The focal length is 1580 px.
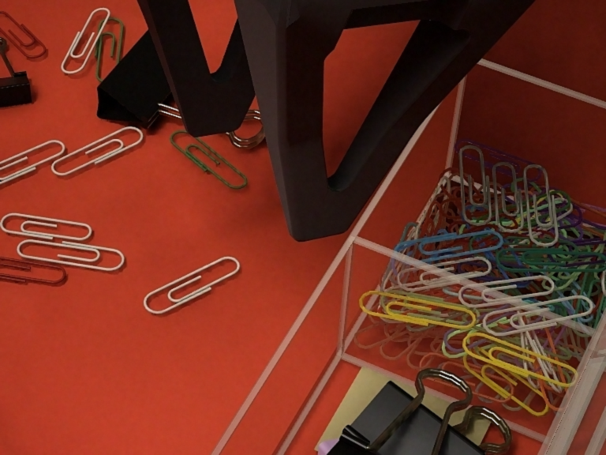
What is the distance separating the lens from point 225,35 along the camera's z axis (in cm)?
52.6

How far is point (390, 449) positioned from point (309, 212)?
0.242 ft

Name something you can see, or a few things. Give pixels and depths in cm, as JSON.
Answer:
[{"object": "white paper clip", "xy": [72, 46], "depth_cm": 51.6}, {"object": "white paperclip", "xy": [523, 278], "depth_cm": 43.1}, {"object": "black binder clip", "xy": [346, 447], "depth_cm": 38.3}]

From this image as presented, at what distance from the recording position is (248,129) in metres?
0.497

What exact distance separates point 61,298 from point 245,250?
2.19 inches

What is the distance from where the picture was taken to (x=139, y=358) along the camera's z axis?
435 mm

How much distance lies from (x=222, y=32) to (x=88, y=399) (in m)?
0.154

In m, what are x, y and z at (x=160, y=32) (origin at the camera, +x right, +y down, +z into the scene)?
(-0.034, -0.047, 0.377)

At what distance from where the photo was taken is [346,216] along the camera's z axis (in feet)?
1.192

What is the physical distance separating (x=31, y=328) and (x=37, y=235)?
0.033m

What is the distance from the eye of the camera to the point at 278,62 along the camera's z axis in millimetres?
312

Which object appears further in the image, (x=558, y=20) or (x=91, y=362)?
(x=558, y=20)

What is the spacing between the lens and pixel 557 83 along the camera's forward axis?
1.699ft

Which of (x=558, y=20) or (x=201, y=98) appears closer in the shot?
(x=201, y=98)

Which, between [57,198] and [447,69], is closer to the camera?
[447,69]

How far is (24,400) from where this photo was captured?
0.424 m

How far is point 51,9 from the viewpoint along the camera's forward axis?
0.531 m

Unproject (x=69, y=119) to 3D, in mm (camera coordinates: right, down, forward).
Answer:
(-73, -34, 497)
